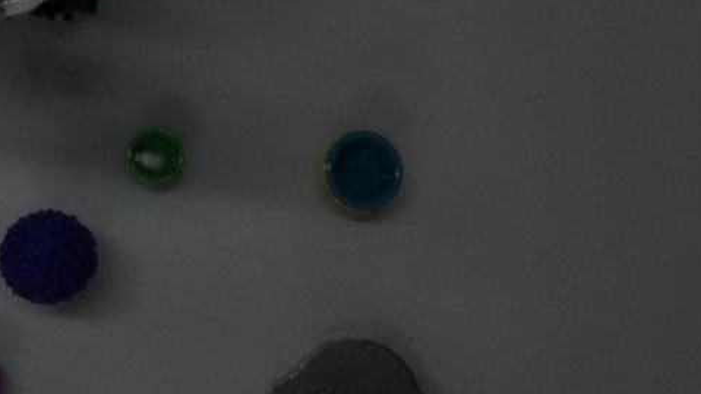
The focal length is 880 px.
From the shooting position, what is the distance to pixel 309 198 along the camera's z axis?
0.92 m

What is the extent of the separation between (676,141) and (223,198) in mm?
541

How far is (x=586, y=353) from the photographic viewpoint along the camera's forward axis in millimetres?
991

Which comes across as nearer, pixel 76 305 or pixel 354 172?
pixel 76 305

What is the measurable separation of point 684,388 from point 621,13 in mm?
444

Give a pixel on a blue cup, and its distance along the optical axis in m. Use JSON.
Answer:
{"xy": [344, 170], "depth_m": 0.918}

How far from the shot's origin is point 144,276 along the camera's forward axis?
34.42 inches

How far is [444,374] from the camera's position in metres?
0.95

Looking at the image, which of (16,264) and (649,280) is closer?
(16,264)

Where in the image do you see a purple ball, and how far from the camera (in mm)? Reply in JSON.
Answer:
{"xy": [32, 270], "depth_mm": 743}

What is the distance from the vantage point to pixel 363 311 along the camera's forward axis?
92.9cm

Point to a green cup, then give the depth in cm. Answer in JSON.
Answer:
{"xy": [141, 151], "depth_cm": 87.5}

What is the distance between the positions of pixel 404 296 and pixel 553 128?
26.1 cm

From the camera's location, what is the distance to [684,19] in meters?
1.05

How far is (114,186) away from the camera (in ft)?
2.87

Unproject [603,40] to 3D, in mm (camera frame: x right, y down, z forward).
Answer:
(296, -183, 1025)

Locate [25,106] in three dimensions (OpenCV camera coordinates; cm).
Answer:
(-31.8, -8.9, 85.7)

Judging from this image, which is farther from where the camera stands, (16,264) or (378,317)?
(378,317)

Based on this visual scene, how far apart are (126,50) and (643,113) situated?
1.940 ft

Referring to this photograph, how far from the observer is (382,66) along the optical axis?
95.4 centimetres
